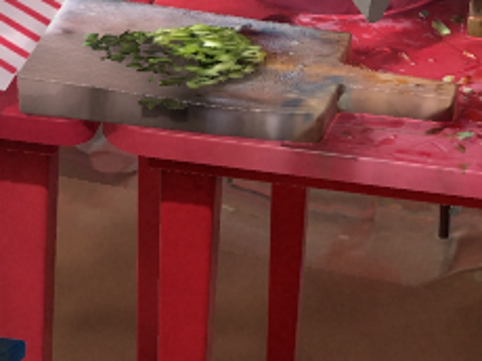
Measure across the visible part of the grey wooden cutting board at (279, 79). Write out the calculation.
True span: about 42.7 cm
Opposite edges: (31, 51), (458, 100)
Span in the image = sqrt((458 - 31)^2 + (100 - 51)^2) = 430 px
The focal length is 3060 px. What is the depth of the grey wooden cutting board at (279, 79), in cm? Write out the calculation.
Depth = focal length * true span / span in the image = 3060 * 42.7 / 430 = 303.9 cm
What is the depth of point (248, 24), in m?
3.157
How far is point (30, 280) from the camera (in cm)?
316.8
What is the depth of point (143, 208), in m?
3.897
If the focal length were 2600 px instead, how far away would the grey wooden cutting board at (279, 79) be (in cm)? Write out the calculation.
Depth = focal length * true span / span in the image = 2600 * 42.7 / 430 = 258.2 cm
